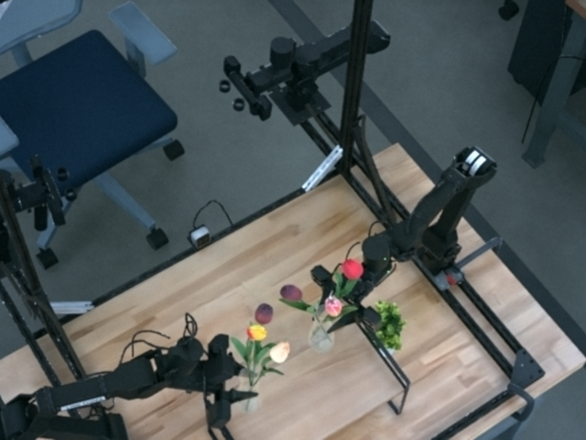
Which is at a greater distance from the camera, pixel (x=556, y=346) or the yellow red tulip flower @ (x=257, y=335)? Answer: pixel (x=556, y=346)
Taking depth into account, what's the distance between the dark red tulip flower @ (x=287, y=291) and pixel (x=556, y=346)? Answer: 3 ft
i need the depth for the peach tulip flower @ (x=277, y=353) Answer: 7 ft
